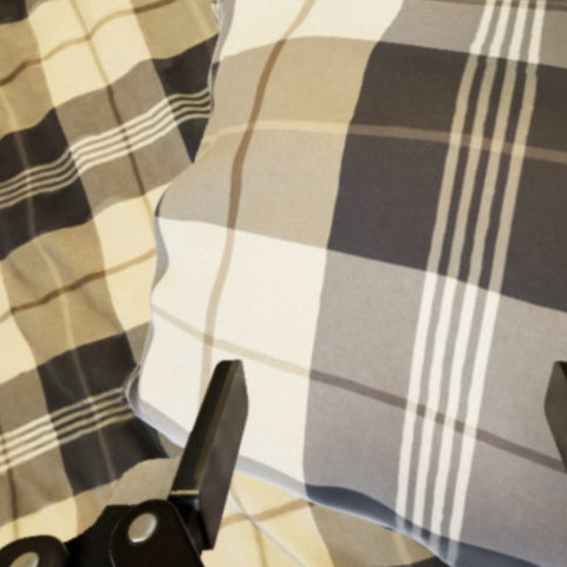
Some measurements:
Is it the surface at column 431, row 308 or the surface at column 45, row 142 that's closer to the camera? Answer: the surface at column 431, row 308
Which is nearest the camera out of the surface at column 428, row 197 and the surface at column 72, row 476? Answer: the surface at column 428, row 197
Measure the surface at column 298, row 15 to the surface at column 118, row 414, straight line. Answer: approx. 49.5 centimetres
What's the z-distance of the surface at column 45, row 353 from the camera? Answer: approx. 66.1 centimetres
